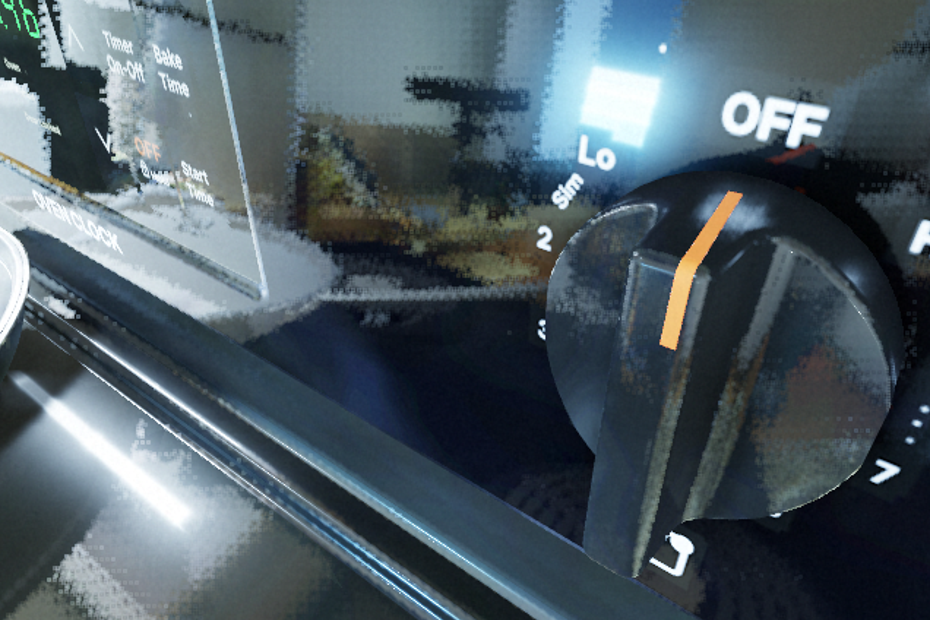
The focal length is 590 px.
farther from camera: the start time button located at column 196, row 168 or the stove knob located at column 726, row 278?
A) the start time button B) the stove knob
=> A
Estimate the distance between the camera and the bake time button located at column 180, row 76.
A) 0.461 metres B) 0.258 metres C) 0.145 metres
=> C
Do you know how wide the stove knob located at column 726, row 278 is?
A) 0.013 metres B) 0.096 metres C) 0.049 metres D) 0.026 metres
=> C
